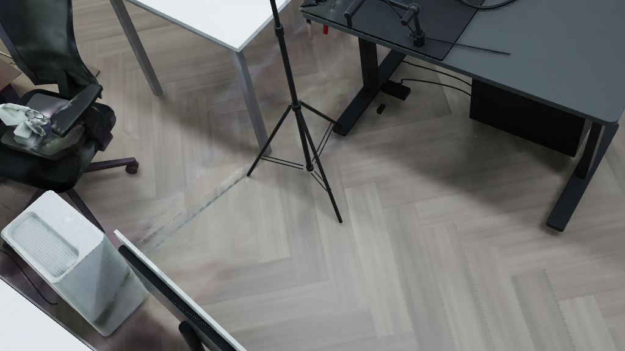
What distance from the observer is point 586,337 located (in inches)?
105.36

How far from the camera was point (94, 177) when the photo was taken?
11.125 ft

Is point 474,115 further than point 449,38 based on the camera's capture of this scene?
Yes

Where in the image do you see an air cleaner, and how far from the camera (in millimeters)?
(97, 277), 2660 millimeters

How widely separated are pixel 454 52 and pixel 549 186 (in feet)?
2.96

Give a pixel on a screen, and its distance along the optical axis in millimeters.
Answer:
(141, 267), 2501 millimeters

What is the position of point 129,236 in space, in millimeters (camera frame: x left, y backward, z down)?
(812, -3179, 272)

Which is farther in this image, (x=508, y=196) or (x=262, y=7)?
(x=508, y=196)

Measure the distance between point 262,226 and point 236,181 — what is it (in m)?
0.28

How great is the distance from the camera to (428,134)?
3288 mm

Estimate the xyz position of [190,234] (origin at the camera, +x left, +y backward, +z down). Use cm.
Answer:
(53.6, -314.4, 26.1)

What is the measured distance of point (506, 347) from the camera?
105.99 inches

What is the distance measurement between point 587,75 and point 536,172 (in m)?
0.81

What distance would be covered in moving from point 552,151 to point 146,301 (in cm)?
186.1

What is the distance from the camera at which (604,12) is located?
2.50 metres

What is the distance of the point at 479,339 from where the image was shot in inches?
107.21

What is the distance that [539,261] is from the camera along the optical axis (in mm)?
2869

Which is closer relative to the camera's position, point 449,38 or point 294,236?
point 449,38

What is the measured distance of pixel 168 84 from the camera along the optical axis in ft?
12.03
